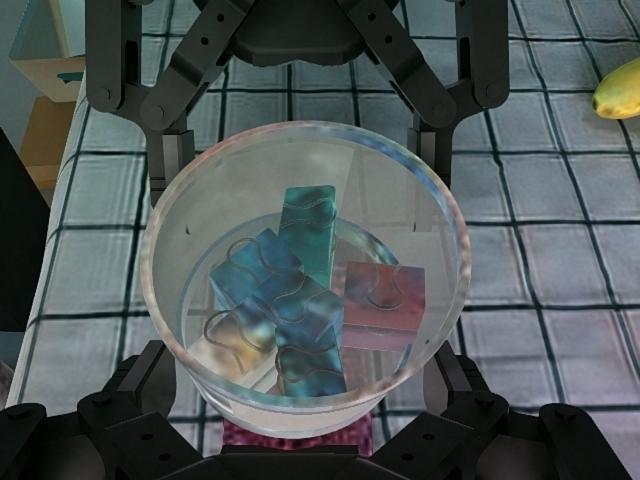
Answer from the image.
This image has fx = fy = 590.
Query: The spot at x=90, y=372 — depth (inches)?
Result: 9.9 in from the camera.
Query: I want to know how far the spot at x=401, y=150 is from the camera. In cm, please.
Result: Maybe 20.0 cm.
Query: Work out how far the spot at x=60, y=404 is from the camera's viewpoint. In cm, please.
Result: Somewhere near 24.4 cm.
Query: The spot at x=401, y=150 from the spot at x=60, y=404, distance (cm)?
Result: That's roughly 17.4 cm.
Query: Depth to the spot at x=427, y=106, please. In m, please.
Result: 0.204 m or so.
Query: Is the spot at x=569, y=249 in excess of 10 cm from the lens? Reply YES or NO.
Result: YES.
